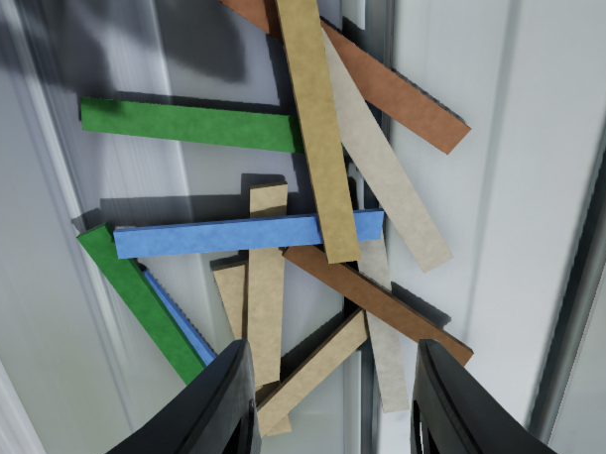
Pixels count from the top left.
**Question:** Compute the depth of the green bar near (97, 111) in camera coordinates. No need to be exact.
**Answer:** 5 inches

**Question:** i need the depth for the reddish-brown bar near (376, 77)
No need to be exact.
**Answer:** 5 inches

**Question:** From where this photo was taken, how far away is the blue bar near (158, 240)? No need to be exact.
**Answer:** 6 inches

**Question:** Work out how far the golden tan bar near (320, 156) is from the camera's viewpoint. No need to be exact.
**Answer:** 5 inches

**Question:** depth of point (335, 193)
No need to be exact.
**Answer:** 6 inches

